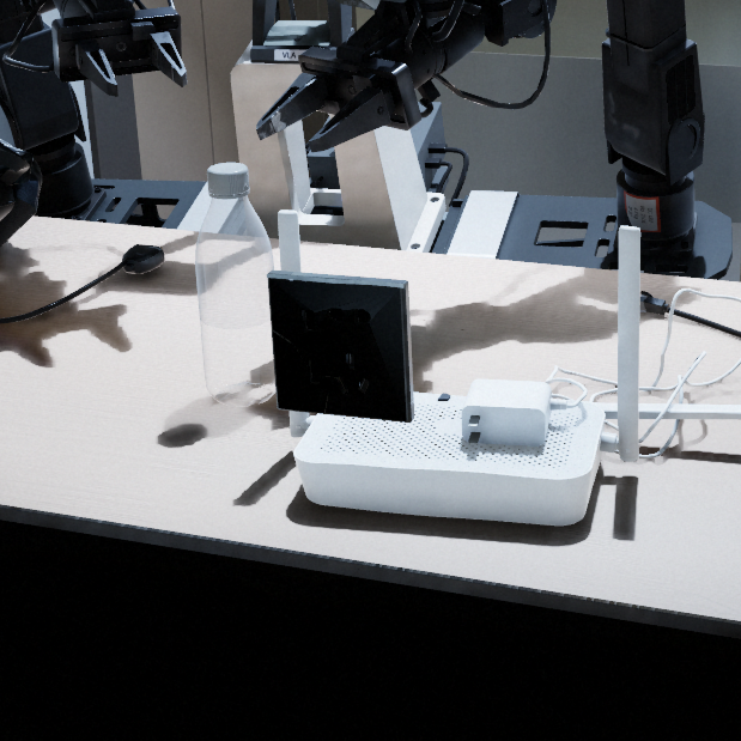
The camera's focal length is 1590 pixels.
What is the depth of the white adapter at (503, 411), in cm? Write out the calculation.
Physical span ≈ 6.0 cm
Endpoints: (462, 410), (550, 414)
Span in pixels = √((550 - 462)² + (414 - 410)²) = 88 px
Distance from the camera = focal length × physical span / span in pixels = 1590 × 6.0 / 88 = 108.4 cm
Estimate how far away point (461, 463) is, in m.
1.024
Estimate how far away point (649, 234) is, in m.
1.582
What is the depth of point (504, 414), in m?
1.039
